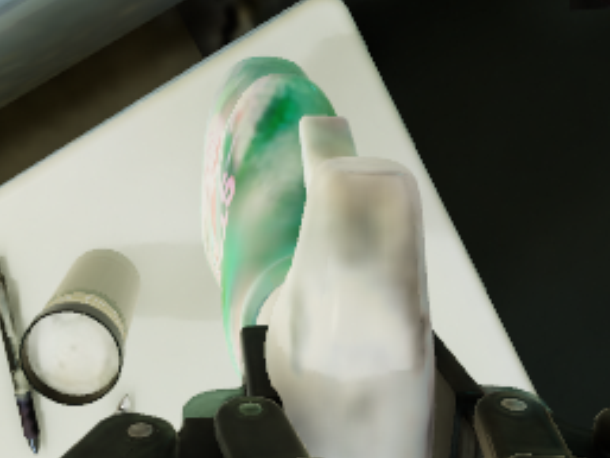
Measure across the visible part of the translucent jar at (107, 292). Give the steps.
Actual size ≈ 4.5 cm
Edges: (66, 272), (136, 306)
Apparent size = √((136 − 66)² + (306 − 272)²) = 78 px
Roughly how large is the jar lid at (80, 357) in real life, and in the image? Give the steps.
Actual size ≈ 5.2 cm
Edges: (26, 330), (119, 377)
Apparent size = √((119 − 26)² + (377 − 330)²) = 104 px
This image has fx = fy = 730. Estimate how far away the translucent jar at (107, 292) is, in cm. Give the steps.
Depth = focal length × actual size / apparent size = 730 × 4.5 / 78 = 42.1 cm
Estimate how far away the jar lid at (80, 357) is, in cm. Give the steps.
Depth = focal length × actual size / apparent size = 730 × 5.2 / 104 = 36.5 cm
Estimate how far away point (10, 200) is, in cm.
45.5
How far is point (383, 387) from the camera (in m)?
0.122
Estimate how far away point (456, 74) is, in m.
1.353
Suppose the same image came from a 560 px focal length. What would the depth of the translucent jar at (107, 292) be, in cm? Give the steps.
Depth = focal length × actual size / apparent size = 560 × 4.5 / 78 = 32.3 cm
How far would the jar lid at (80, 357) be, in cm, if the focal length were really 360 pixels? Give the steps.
Depth = focal length × actual size / apparent size = 360 × 5.2 / 104 = 18.0 cm
